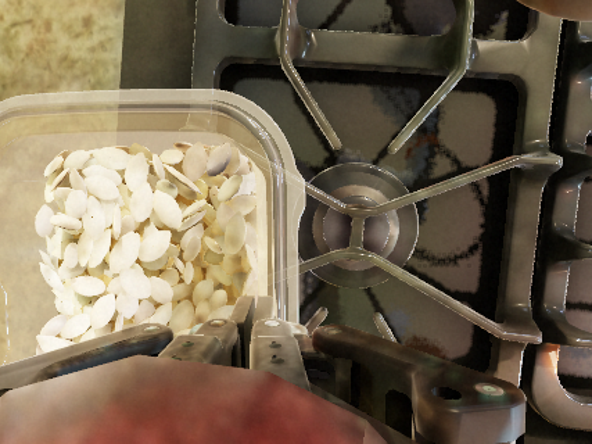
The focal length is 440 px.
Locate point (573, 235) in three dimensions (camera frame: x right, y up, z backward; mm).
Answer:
(169, -8, -272)

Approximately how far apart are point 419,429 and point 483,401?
0.54 inches

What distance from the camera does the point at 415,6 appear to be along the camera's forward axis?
0.30 metres

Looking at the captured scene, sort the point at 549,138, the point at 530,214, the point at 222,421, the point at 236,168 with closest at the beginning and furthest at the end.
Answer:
the point at 222,421 → the point at 236,168 → the point at 530,214 → the point at 549,138

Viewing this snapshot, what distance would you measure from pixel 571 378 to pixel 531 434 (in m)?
0.05

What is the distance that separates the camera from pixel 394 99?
30.5cm

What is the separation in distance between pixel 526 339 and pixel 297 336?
0.563 feet

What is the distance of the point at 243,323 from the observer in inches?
5.66

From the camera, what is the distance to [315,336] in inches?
5.03

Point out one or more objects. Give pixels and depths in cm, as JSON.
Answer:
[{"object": "grate", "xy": [377, 49], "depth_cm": 27.7}, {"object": "seeds", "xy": [72, 257], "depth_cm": 19.5}]

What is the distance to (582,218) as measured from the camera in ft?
0.98

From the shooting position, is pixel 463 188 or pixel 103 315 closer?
pixel 103 315

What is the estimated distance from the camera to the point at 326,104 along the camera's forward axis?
30.8 centimetres

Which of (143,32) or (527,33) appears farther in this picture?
(143,32)

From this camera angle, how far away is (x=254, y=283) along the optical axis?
196 millimetres

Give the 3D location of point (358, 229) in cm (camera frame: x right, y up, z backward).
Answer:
(3.6, -0.4, -25.8)

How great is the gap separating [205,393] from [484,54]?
287 millimetres

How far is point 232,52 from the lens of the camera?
0.933ft
